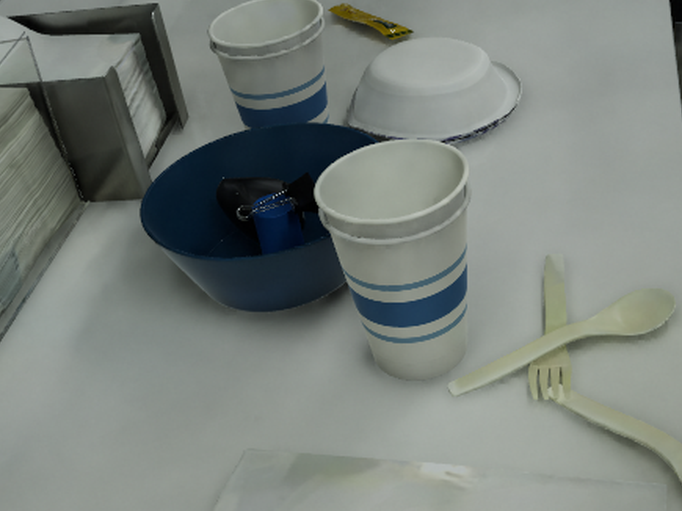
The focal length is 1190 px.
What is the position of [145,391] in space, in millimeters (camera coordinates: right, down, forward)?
(-125, 87, 762)

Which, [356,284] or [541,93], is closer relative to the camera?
[356,284]

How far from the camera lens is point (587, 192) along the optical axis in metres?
0.864

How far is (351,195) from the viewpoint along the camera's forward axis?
2.353ft

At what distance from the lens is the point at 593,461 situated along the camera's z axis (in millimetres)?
648

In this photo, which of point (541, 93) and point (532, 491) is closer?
point (532, 491)

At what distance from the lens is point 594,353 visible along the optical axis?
71.9 cm

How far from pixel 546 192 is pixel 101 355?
340 mm

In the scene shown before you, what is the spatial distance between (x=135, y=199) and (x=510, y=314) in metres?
0.350

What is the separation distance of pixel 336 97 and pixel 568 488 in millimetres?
513

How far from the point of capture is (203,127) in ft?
3.448

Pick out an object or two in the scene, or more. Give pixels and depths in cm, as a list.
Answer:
- paper cup [375,187]: 72.4 cm
- plastic spoon [659,304]: 73.6 cm
- metal napkin holder [101,141]: 93.6 cm

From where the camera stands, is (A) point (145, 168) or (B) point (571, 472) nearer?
(B) point (571, 472)

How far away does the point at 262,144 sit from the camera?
0.888 m

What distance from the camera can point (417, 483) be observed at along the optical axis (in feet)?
2.141

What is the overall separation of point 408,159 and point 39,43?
0.447 meters

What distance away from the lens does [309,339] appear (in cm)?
77.7

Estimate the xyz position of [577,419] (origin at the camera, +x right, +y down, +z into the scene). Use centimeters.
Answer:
(13.4, 9.3, 67.6)
